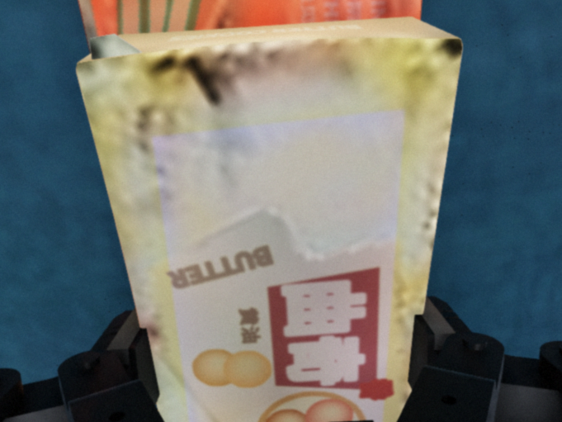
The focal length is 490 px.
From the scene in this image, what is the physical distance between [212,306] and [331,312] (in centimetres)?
3.0

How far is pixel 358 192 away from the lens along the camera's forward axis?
108 mm

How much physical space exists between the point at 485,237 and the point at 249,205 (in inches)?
5.84

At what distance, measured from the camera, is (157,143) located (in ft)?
0.333

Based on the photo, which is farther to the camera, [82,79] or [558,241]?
[558,241]

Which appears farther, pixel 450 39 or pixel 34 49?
pixel 34 49

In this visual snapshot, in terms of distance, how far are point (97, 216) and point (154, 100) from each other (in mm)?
123

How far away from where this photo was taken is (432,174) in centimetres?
10.6

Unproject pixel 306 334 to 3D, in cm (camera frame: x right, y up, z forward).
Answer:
(0.7, -3.1, 12.5)

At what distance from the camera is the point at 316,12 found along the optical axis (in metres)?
0.123

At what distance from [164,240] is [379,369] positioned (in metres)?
0.067

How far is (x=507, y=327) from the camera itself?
244 millimetres

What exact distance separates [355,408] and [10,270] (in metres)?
0.164

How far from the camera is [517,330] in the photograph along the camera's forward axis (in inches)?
9.66

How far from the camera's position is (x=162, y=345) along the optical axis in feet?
0.411

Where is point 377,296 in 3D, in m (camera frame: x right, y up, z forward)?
(0.024, -0.021, 0.120)

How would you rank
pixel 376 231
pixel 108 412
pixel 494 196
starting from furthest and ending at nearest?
pixel 494 196 > pixel 376 231 > pixel 108 412

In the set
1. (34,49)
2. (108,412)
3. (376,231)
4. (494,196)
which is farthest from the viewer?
(494,196)

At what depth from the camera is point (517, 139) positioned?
0.196 m

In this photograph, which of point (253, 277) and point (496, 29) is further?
point (496, 29)

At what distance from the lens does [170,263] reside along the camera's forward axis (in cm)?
11.5

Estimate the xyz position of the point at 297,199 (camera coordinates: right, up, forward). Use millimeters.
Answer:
(4, 3, 108)

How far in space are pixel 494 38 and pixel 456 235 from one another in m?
0.084
